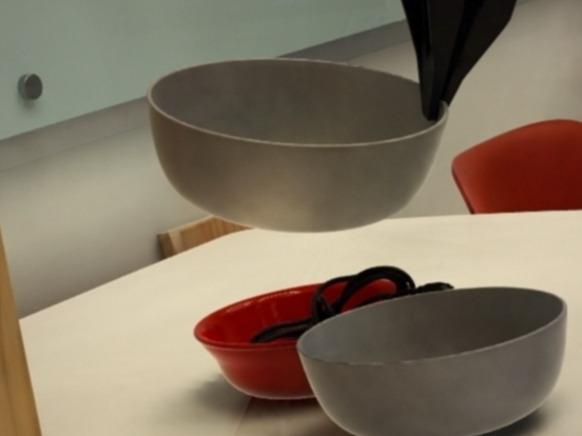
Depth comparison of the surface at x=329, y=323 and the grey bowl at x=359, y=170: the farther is the surface at x=329, y=323.
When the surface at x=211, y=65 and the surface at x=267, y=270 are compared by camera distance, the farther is the surface at x=267, y=270.
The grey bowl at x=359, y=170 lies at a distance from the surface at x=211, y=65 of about 0.16 m.
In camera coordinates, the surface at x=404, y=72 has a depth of 2.38 m.
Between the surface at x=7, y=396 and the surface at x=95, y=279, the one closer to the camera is the surface at x=7, y=396.
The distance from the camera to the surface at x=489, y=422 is 1.15 m.
